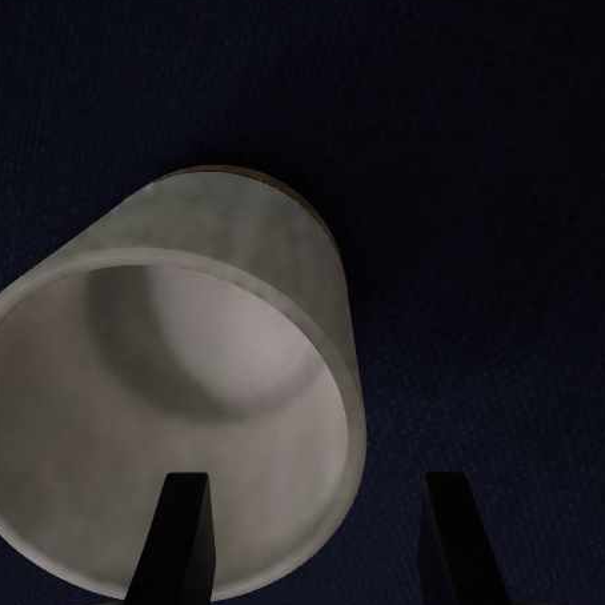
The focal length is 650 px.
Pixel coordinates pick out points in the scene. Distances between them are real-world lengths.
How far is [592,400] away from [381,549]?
112 millimetres

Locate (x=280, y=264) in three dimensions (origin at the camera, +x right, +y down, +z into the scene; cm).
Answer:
(-0.5, -0.8, 13.5)

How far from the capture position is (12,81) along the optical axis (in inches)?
8.63

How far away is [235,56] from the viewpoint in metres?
0.214

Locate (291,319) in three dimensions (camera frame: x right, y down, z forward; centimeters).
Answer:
(-0.2, 0.3, 12.4)

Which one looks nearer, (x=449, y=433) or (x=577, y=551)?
(x=449, y=433)

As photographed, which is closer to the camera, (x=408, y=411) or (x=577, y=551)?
(x=408, y=411)

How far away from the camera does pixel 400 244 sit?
0.236 meters

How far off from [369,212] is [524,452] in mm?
122

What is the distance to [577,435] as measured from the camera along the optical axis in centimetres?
26.4

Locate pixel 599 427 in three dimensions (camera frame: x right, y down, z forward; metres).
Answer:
(0.121, 0.051, 0.262)

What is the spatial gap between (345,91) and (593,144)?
0.088 metres

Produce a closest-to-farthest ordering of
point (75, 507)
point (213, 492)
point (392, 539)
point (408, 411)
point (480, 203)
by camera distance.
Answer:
point (75, 507)
point (213, 492)
point (480, 203)
point (408, 411)
point (392, 539)

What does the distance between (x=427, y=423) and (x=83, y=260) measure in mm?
179

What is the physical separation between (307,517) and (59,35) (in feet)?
0.563

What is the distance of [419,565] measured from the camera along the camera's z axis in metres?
0.117

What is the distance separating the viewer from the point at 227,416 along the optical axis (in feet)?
0.718

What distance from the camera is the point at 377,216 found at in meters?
0.233

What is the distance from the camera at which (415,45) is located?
8.33 inches

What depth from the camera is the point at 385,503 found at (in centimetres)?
27.9

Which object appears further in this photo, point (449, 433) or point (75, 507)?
point (449, 433)

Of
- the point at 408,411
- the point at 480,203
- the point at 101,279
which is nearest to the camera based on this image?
the point at 101,279

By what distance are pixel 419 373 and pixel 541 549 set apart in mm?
106
